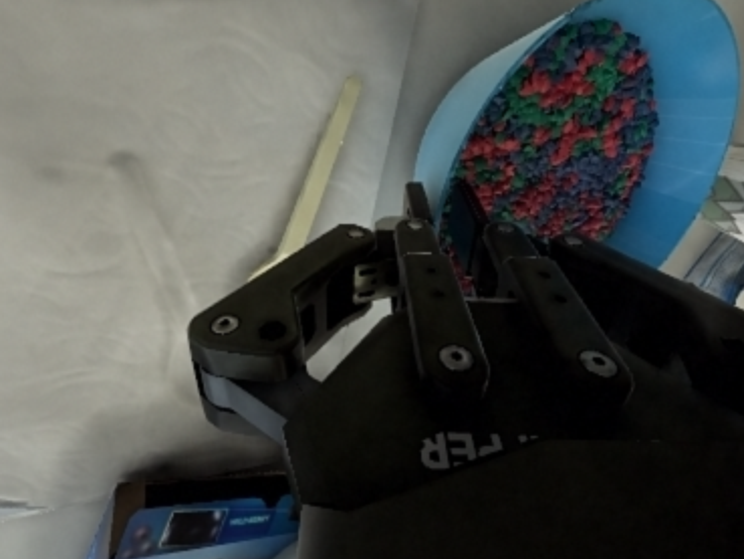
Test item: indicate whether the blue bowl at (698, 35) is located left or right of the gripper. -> Should be right.
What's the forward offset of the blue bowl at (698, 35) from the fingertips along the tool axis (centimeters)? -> Still 4.3 centimeters.
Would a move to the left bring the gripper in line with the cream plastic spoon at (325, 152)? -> Yep
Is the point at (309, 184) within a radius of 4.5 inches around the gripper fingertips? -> Yep
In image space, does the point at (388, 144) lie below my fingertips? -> Nope.
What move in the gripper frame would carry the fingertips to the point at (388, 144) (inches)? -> In the end effector's own frame, reaching the point at (388, 144) takes a move of 0.7 inches left, 0.5 inches up and 1.8 inches forward.
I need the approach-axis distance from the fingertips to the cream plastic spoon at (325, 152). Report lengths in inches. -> Close to 1.0 inches.
